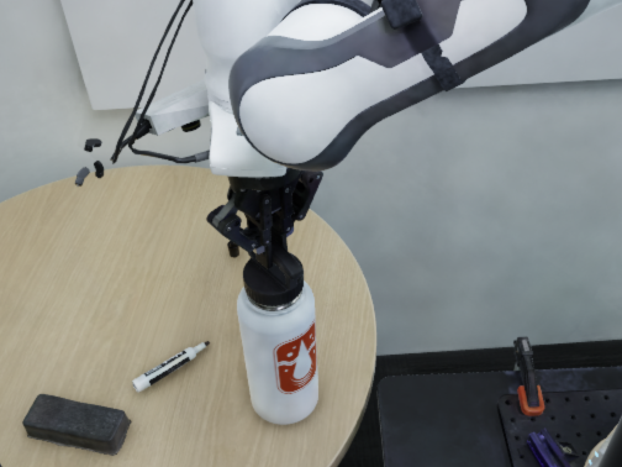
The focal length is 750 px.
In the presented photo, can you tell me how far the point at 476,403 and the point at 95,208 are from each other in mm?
718

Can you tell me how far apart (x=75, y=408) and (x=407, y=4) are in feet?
2.418

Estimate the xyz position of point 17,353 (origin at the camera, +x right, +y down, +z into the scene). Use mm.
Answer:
(-418, 172, 1069)

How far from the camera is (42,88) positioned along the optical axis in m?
1.275

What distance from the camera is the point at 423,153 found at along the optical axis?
4.664 ft

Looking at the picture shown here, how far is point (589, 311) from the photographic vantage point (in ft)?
5.918

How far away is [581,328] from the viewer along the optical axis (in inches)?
72.83

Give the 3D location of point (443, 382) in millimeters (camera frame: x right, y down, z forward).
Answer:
(178, 199, 996)

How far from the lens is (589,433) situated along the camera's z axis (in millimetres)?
921

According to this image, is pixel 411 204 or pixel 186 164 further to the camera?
pixel 411 204

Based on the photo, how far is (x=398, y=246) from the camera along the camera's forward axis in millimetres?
1600

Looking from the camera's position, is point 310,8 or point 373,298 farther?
point 373,298

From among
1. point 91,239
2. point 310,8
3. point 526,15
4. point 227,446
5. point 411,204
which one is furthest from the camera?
point 411,204

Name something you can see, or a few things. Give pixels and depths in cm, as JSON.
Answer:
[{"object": "white black marker", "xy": [146, 381], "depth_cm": 100.9}, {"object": "white bottle", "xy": [288, 326], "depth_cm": 83.5}, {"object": "black lid", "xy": [273, 289], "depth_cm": 81.2}, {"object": "black eraser", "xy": [107, 437], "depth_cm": 93.4}]

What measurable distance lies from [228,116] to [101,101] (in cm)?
70.5

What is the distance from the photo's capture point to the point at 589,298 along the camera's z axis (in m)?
1.766

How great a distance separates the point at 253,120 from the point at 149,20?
73.8cm

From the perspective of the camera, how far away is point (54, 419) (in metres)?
0.955
